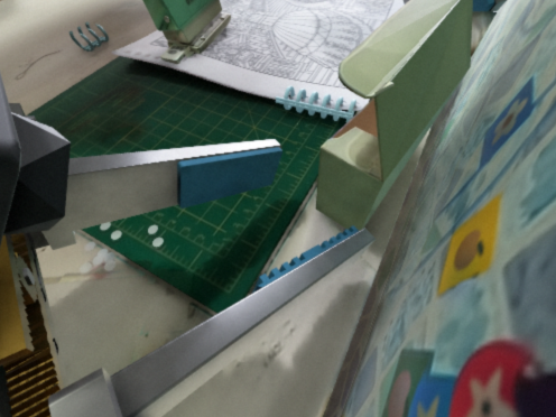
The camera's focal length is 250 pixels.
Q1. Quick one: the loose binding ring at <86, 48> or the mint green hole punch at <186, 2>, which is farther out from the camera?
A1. I think the loose binding ring.

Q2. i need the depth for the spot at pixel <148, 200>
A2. Close to 3.7 in.

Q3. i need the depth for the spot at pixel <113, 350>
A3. 4.7 in from the camera.

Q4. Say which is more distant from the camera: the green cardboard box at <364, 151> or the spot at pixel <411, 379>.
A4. The green cardboard box at <364, 151>, it's more distant.

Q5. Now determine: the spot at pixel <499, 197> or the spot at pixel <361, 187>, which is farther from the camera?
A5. The spot at pixel <361, 187> is more distant.

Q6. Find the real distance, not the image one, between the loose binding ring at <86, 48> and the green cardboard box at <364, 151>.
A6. That's roughly 11.5 in.

